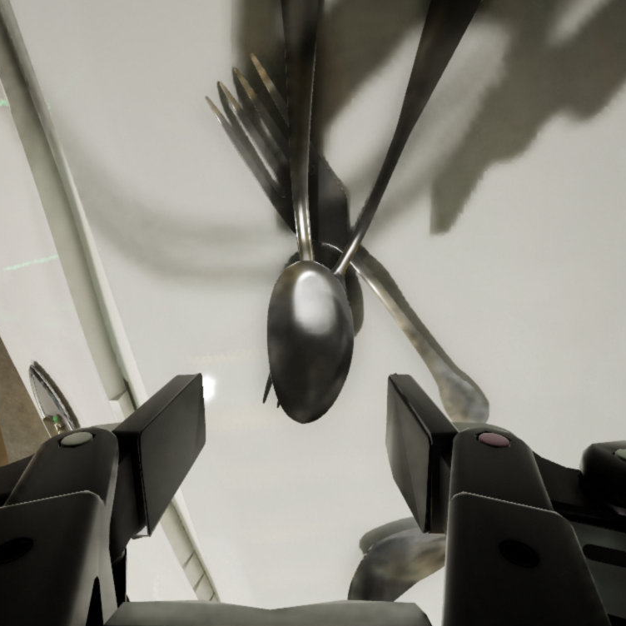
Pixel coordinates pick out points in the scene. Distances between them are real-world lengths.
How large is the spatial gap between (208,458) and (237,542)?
61mm

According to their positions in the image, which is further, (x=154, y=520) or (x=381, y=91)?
(x=381, y=91)

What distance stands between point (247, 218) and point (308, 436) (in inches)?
4.29

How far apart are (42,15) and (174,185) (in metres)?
0.067

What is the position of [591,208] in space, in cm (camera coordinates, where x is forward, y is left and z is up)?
(15.2, -11.0, 4.1)

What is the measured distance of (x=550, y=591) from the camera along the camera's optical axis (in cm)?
3.0

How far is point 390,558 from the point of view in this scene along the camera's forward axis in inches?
8.51

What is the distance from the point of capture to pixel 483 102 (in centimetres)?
13.7

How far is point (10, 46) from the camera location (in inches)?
5.93

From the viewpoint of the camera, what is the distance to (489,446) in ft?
0.196

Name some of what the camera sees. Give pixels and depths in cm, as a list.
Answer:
- utensil (464, 398): 18.0 cm
- spoon (312, 324): 16.3 cm
- fork (448, 35): 12.6 cm

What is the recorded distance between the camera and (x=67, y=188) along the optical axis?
0.175m

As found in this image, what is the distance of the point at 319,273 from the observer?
153 millimetres

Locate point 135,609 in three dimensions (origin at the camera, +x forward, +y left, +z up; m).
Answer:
(0.036, 0.017, -0.028)

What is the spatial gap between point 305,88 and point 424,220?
0.213 ft

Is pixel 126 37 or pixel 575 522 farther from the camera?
pixel 126 37

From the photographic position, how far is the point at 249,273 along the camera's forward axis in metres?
0.159
